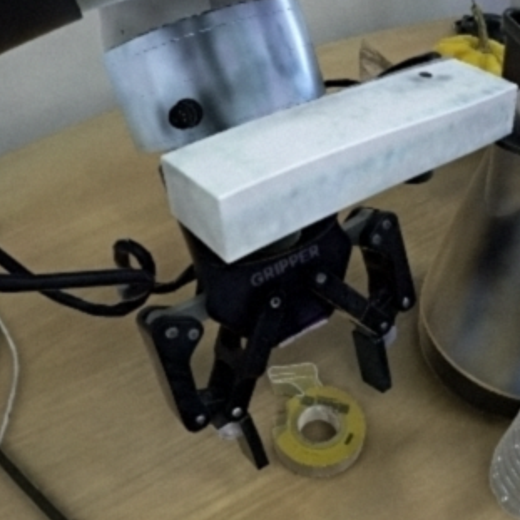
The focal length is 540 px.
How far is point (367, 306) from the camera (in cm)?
27.2
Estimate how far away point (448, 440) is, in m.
0.31
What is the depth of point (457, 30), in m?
0.76
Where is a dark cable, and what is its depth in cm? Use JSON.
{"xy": [32, 492], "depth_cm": 30.5}
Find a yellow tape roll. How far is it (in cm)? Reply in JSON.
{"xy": [343, 407], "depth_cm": 32.1}
